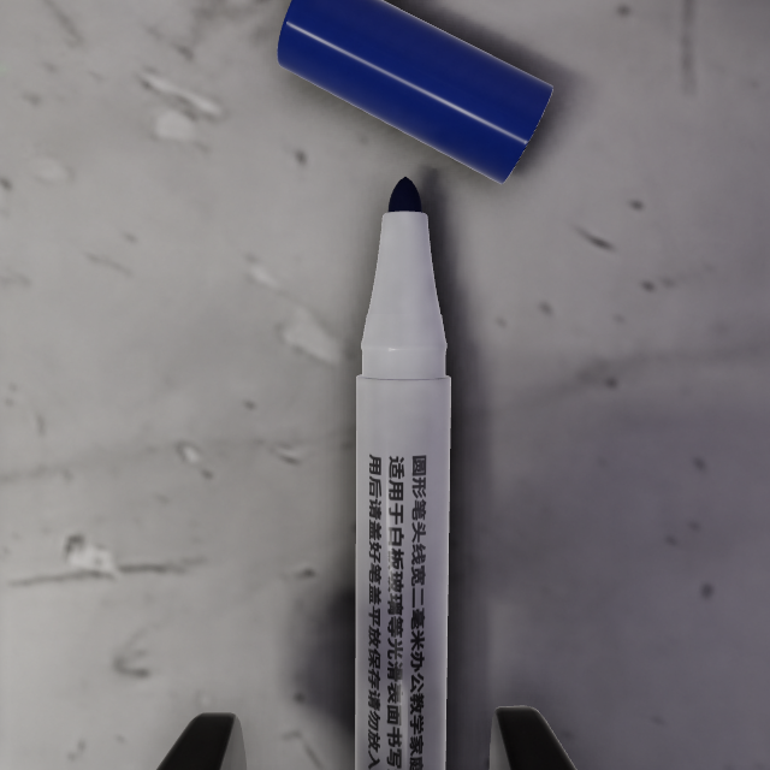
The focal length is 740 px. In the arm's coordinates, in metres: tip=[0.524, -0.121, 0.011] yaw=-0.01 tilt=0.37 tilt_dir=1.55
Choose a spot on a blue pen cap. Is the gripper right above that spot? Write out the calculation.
Blue pen cap: at (359, 48)
Where the gripper would land: (361, 718)
Gap right in the picture ≈ -0.001 m
Gap up in the picture ≈ 0.089 m
Picture right, in the arm's axes = (cos(yaw), sin(yaw)) = (cos(-0.01), sin(-0.01)) = (1.000, -0.010)
Picture up, in the arm's axes = (-sin(yaw), cos(yaw)) = (0.010, 1.000)
Move = gap right · picture right + gap up · picture up = -0.001 · (1.000, -0.010) + 0.089 · (0.010, 1.000) = (0.000, 0.089) m
Target = tip + move = (0.524, -0.121) + (0.000, 0.089) = (0.524, -0.032) m
Length of the move = √(0.000² + 0.089²) = 0.089 m
Lined up (within 0.02 m)? 0.089 ≥ 0.02, so no
